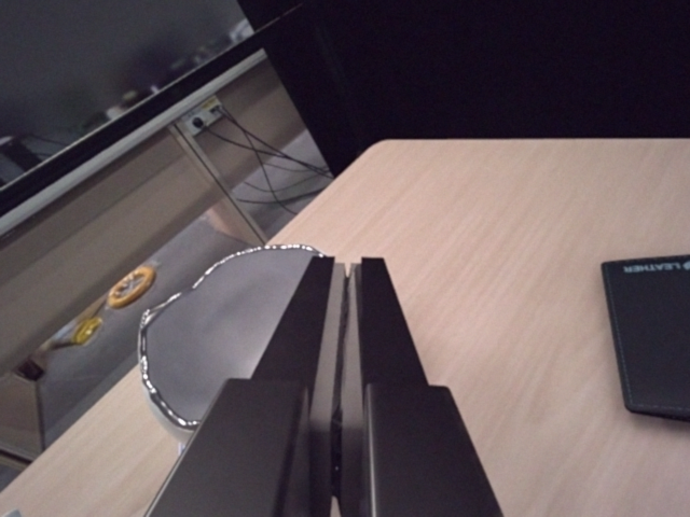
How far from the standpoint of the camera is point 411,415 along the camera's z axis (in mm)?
27

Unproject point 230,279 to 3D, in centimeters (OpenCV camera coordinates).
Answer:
(-8.6, 1.6, 26.7)

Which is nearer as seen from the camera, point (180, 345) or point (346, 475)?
point (346, 475)

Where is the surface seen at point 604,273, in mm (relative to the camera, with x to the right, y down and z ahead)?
(162, 9, 222)

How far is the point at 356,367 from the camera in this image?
0.040m

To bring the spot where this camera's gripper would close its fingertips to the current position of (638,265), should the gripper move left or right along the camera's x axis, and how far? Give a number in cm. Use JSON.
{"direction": "right", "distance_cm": 17.7}

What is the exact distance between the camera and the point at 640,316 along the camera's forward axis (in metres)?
0.193

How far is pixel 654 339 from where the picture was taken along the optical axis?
0.597 feet

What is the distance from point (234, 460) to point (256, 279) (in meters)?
0.260

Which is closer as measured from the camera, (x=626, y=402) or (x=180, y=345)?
(x=626, y=402)

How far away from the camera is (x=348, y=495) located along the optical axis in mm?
36

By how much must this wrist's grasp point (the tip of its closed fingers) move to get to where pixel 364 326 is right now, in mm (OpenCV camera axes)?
(2, 2, -24)

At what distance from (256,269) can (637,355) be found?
0.780 feet

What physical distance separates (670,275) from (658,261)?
0.040ft

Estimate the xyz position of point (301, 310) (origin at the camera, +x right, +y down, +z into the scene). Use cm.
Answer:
(-0.6, 0.7, 5.0)

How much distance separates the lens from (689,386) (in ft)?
0.531

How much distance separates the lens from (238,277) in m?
0.270

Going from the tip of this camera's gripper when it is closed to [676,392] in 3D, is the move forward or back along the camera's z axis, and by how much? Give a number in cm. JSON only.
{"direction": "forward", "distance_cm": 9.1}

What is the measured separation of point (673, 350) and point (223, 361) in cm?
27.4

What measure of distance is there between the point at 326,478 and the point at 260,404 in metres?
0.013

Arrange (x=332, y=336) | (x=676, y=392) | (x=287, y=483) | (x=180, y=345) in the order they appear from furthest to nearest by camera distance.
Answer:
(x=180, y=345) > (x=676, y=392) > (x=332, y=336) > (x=287, y=483)

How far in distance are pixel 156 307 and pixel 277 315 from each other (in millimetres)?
107

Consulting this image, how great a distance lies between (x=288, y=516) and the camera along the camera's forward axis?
0.023 meters

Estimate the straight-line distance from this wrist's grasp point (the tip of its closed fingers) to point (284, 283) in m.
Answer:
0.216

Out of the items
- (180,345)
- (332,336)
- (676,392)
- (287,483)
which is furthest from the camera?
(180,345)

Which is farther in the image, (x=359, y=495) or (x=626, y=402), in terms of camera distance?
(x=626, y=402)

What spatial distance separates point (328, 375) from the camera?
0.128 ft
